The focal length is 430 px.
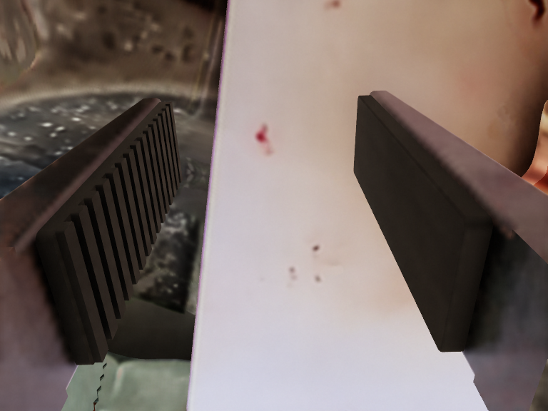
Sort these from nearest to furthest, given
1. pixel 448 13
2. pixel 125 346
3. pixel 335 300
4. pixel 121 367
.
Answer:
pixel 448 13 → pixel 335 300 → pixel 121 367 → pixel 125 346

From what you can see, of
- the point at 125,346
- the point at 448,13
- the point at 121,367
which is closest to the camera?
the point at 448,13

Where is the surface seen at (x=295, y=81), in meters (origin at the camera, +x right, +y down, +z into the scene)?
(0.008, -0.047, 0.160)

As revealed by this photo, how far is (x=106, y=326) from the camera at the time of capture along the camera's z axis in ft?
0.194

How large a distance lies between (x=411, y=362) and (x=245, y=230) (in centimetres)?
10.1

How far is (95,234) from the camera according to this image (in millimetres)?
57

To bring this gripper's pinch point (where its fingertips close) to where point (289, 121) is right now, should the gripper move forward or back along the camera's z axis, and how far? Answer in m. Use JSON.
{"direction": "forward", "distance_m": 0.056}

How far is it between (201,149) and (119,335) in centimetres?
18.0

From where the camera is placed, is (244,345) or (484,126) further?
(244,345)

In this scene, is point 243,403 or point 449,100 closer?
point 449,100

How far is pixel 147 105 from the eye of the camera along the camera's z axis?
95 millimetres

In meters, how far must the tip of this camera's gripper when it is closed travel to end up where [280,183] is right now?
0.064

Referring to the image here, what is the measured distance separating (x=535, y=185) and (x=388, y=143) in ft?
0.362

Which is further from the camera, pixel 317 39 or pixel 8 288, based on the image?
pixel 317 39

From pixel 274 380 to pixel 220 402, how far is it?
0.029 meters

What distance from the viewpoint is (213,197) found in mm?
174

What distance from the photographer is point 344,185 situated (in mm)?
173

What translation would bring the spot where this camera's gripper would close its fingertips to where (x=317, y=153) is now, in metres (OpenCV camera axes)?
(0.019, -0.003, 0.060)

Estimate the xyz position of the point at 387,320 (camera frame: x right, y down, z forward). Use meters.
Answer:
(0.051, 0.051, 0.192)

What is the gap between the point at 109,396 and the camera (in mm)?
235

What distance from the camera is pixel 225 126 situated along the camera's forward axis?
0.165 meters

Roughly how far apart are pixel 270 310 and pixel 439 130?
0.135m

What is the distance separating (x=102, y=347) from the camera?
0.186 ft

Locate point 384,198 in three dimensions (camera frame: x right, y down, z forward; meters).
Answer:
(0.021, -0.001, 0.081)

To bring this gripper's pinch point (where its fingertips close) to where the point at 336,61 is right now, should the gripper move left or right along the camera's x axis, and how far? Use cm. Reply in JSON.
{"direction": "right", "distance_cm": 2.5}

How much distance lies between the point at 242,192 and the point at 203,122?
0.125 feet

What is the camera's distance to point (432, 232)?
0.187 feet
